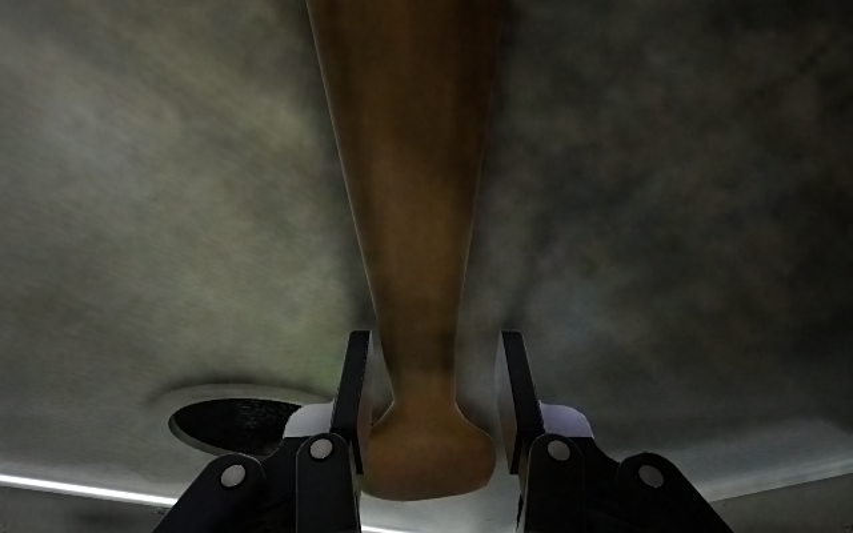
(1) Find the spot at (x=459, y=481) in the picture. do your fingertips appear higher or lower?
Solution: The fingertips are higher in the picture.
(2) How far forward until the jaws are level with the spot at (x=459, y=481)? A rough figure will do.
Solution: The along-axis distance from the fingertips to the spot at (x=459, y=481) works out to 3 cm.
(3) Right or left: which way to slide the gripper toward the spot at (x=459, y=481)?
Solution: Relative to my fingers, the spot at (x=459, y=481) is on my right.
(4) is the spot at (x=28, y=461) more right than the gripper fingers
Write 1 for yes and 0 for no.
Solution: 0
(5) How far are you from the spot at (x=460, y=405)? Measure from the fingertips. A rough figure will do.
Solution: Measured from the fingertips, the spot at (x=460, y=405) is 6 cm away.
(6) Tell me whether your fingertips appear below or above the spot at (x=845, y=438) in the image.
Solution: In the image, the fingertips are above the spot at (x=845, y=438).
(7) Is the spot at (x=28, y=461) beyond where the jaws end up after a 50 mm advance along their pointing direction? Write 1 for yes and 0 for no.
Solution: 0
